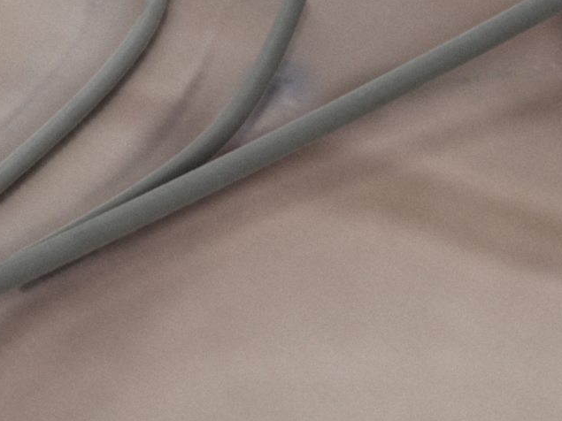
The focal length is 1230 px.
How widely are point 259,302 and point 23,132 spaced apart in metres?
0.08

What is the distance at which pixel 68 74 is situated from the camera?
330 mm

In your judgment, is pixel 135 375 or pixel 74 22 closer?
pixel 135 375

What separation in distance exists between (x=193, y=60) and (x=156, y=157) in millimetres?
33

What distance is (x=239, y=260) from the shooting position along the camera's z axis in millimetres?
292

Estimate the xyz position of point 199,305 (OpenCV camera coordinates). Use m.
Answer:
(-0.019, 0.022, 0.286)

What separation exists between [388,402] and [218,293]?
4.8 cm

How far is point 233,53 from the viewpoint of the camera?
0.33m

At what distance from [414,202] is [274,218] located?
3.4cm

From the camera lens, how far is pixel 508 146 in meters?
0.30

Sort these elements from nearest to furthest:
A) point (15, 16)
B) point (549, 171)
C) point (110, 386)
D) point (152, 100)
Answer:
1. point (110, 386)
2. point (549, 171)
3. point (152, 100)
4. point (15, 16)

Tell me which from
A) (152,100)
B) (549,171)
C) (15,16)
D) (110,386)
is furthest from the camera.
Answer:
(15,16)

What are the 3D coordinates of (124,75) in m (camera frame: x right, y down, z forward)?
(-0.042, -0.036, 0.328)

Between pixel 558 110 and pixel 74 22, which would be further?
pixel 74 22

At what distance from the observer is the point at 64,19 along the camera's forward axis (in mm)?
341

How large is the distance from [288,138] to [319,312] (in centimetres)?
4.1

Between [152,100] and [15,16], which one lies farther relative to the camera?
[15,16]

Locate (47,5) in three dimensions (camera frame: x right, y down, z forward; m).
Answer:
(-0.065, -0.057, 0.345)

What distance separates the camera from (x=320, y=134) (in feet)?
0.96

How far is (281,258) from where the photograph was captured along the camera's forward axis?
291 mm

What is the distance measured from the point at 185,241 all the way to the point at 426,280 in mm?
58

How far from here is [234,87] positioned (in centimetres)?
32.2

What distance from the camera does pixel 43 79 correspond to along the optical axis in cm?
33.0
